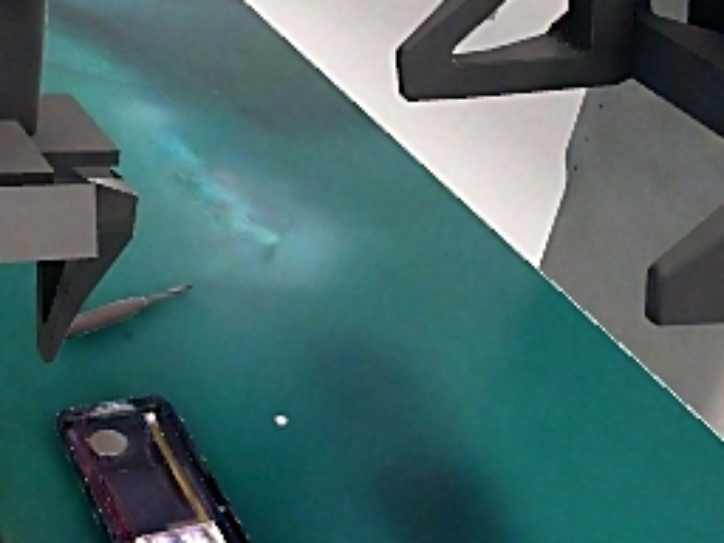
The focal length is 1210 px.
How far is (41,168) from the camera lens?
14.07 inches

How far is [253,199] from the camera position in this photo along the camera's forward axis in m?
0.763

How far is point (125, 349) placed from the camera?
0.605 metres

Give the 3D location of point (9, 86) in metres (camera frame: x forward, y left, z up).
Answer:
(0.403, 0.120, 0.063)

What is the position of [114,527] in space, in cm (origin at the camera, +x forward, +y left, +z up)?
(49.8, 10.2, -10.4)

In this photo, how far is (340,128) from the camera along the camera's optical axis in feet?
2.887

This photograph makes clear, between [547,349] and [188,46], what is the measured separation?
416 mm

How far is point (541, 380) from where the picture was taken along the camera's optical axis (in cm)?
66.6

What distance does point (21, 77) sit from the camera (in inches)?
15.98

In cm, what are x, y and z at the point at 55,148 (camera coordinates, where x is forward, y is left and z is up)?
(41.7, 10.8, 4.3)

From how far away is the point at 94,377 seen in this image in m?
0.581

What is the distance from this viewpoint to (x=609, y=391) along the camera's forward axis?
672mm

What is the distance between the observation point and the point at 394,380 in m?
0.635
